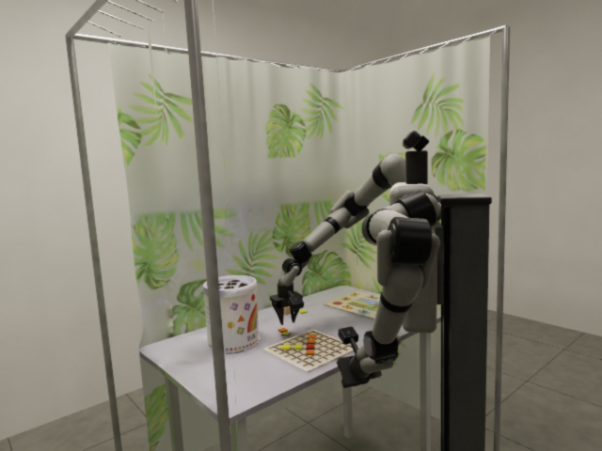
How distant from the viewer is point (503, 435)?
2068 millimetres

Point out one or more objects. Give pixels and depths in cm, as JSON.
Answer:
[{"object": "wooden peg puzzle board", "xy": [351, 304], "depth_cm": 179.4}, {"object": "grid board", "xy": [331, 345], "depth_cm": 142.5}]

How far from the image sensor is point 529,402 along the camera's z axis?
2.33 m

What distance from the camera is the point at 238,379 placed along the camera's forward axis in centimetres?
123.4

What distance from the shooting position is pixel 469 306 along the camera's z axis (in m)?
1.18

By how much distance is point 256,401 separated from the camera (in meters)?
1.11

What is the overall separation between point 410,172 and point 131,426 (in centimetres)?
203.2

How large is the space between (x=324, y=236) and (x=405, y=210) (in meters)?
0.52

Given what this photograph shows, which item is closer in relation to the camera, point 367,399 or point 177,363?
point 177,363

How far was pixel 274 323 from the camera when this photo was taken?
1646 mm

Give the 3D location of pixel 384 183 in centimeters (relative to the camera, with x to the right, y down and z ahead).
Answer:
(26.8, -13.5, 138.2)

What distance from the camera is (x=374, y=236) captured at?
3.154 ft

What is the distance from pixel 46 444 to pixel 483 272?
2.25m

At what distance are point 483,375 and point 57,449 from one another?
80.93 inches

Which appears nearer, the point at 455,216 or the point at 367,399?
the point at 455,216

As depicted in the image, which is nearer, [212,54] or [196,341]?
[196,341]

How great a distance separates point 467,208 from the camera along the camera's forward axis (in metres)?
1.14

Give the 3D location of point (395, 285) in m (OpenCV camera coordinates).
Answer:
(0.176, 0.111, 0.798)
